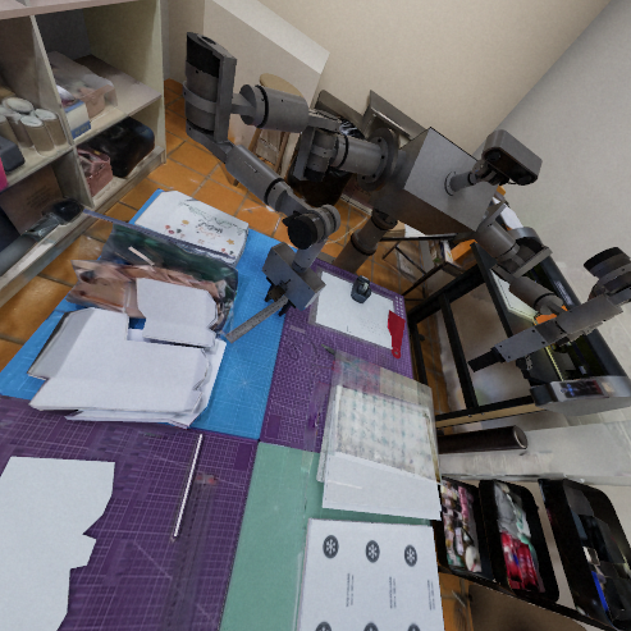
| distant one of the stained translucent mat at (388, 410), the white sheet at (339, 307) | the white sheet |
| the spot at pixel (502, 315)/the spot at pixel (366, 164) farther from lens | the spot at pixel (502, 315) |
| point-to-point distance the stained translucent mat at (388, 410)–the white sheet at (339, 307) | 0.34 metres |
